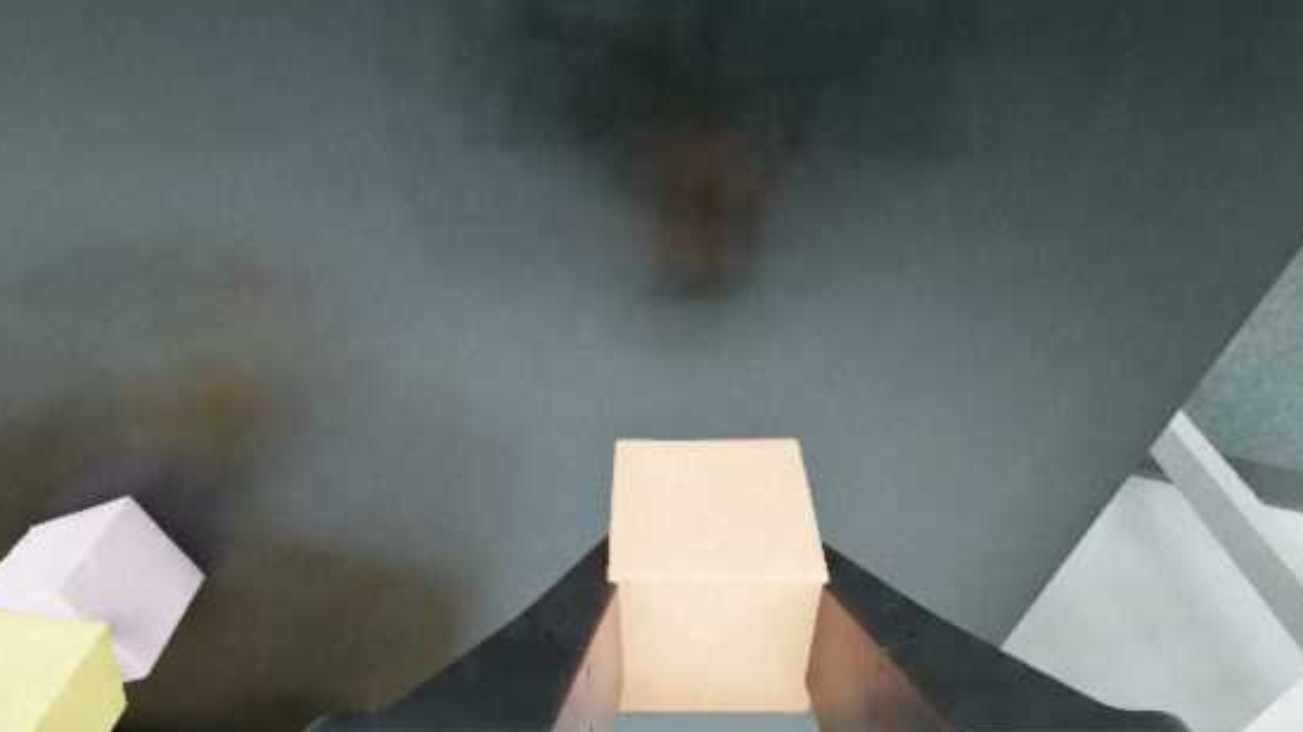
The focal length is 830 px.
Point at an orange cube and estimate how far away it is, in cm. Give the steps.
Location: (735, 517)
Edge pixels: (719, 440), (719, 710)
Span in pixels = 710 - 440 = 270 px
True span: about 4.7 cm
Depth = focal length * true span / span in pixels = 830 * 4.7 / 270 = 14.4 cm
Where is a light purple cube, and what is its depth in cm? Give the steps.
Location: (93, 581)
Edge pixels: (24, 537), (174, 625)
Span in pixels = sqrt((174 - 24)^2 + (625 - 537)^2) = 174 px
True span: about 4.9 cm
Depth = focal length * true span / span in pixels = 830 * 4.9 / 174 = 23.4 cm
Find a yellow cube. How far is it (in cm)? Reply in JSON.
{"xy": [60, 700], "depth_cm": 19.2}
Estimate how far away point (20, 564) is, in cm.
22.2
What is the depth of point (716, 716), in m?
0.282
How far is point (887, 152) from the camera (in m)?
0.178
